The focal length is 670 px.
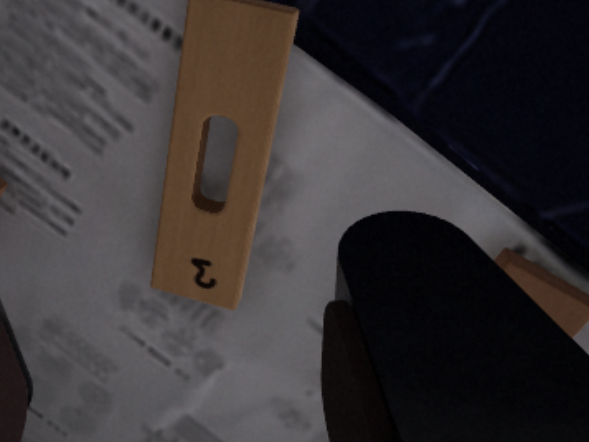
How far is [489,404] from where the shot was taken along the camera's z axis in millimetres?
79

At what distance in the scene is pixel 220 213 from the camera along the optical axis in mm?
193

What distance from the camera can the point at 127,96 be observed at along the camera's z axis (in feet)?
0.631

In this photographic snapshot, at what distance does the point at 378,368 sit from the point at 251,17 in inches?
4.45

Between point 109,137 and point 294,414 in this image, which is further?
point 294,414

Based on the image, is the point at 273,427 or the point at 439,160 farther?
the point at 273,427

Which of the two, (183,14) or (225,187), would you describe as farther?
(225,187)

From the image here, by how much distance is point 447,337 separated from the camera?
0.087 metres

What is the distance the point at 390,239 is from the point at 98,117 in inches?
4.95

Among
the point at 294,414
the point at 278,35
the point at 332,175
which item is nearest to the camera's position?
the point at 278,35

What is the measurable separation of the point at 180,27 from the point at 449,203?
0.290 feet

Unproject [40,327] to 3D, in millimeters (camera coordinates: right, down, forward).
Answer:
(-91, 38, 235)

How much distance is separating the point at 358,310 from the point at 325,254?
0.368 feet

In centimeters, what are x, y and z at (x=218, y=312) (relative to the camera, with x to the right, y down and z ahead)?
(-2.5, 3.0, 21.9)

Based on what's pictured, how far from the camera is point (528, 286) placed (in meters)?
0.186

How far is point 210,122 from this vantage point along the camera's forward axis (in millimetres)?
191

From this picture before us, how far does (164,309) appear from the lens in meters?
0.222

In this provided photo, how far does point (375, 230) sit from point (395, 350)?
23 millimetres

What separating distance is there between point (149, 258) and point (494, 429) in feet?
0.509

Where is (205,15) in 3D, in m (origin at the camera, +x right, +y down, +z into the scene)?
(-0.023, -0.053, 0.171)

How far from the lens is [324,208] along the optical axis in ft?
0.644

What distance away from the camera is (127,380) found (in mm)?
237

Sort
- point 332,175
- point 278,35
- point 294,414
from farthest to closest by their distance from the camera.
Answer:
point 294,414 → point 332,175 → point 278,35
